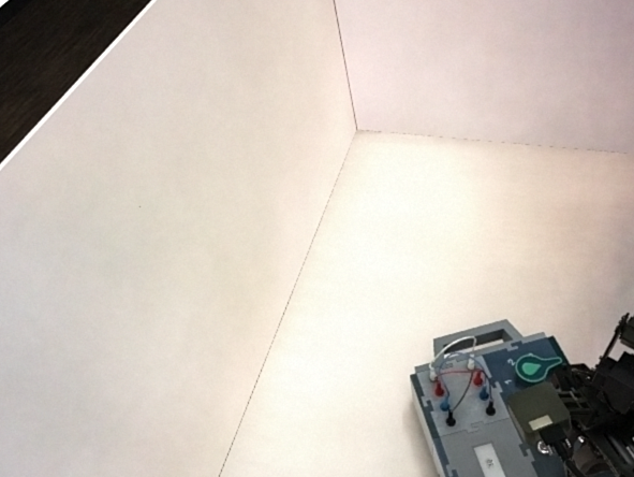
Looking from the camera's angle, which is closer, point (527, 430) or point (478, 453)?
point (527, 430)

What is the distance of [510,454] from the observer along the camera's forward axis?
2.571ft

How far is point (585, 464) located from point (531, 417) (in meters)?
0.106

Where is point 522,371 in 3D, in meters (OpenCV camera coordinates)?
(0.287, 0.184, 0.835)

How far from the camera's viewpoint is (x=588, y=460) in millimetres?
647

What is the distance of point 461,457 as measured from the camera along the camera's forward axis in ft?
2.600

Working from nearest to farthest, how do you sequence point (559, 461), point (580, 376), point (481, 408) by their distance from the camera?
point (580, 376) < point (559, 461) < point (481, 408)

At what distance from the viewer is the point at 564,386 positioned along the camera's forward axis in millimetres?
681

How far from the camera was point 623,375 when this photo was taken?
0.588m

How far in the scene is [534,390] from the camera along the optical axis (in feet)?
2.063

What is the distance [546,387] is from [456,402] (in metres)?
0.232

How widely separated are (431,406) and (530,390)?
0.774 ft

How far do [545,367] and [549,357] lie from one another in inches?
1.46

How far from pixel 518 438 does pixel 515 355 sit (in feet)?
0.412

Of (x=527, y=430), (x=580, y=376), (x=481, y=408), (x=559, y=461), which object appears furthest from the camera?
(x=481, y=408)

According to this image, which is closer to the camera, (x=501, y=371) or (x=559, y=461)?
(x=559, y=461)

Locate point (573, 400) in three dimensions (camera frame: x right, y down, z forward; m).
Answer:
(0.266, 0.167, 0.620)

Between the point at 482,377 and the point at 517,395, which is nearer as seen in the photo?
the point at 517,395

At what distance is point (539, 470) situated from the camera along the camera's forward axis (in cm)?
76.5

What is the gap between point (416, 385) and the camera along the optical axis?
0.870 m

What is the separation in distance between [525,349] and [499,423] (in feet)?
0.405

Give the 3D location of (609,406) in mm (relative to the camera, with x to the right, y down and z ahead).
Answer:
(294, 168, 600)

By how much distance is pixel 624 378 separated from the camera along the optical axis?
58.5 cm
